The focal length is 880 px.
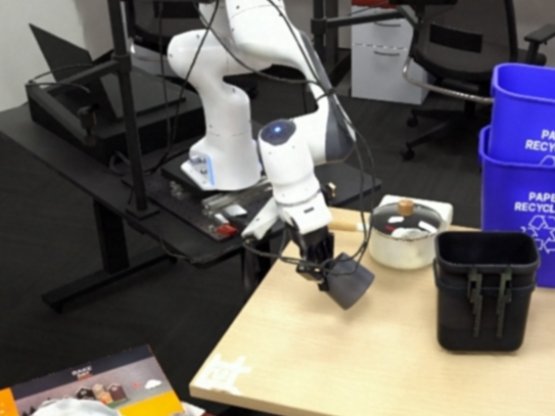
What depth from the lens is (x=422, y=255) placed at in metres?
1.946

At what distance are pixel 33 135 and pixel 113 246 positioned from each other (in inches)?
22.91

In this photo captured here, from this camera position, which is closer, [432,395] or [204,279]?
[432,395]

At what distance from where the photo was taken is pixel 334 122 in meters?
1.648

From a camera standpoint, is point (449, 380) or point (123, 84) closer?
point (449, 380)

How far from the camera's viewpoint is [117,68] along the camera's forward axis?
2089 millimetres

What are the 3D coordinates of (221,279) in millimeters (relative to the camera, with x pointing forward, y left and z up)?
(3325, 209, -268)

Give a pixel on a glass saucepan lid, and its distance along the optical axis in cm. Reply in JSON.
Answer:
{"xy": [401, 218], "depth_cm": 196.8}

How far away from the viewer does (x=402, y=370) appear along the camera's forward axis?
1.660 meters

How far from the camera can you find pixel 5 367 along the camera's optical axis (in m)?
2.927

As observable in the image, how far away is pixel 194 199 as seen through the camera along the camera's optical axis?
7.636ft

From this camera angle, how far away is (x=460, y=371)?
1648mm

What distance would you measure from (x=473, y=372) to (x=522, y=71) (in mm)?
647

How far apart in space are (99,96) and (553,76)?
4.299 ft

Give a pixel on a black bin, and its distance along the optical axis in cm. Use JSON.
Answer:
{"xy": [519, 251], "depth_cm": 168.4}

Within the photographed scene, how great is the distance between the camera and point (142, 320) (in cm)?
312.0

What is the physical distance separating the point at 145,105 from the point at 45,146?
1.055 feet

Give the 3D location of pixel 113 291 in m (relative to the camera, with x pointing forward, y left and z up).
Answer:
(3.286, 0.595, -0.308)

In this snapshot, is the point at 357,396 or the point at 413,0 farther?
the point at 413,0
